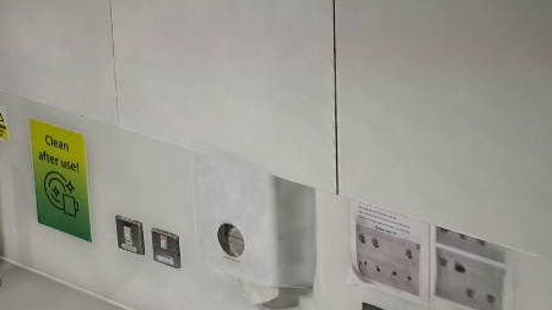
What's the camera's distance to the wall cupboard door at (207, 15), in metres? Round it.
3.3 metres
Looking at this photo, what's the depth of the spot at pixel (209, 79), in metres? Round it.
3.4 metres
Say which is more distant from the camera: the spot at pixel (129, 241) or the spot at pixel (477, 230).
the spot at pixel (129, 241)
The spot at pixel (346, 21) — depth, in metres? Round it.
3.1 metres
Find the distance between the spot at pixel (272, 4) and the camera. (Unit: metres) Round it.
3.2 metres
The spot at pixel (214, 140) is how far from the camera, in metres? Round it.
3.4 metres
